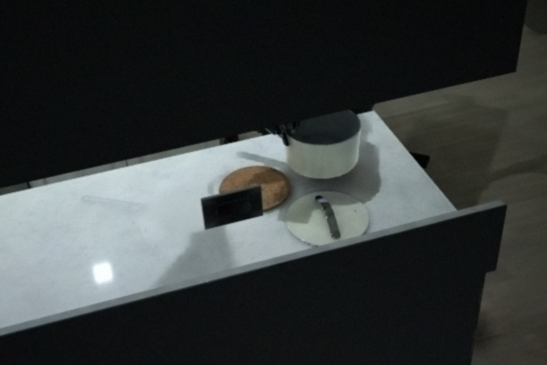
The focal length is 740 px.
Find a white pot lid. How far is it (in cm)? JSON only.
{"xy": [349, 218], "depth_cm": 180.1}
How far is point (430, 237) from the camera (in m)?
1.563
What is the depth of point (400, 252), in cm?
156.4
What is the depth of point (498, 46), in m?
1.330
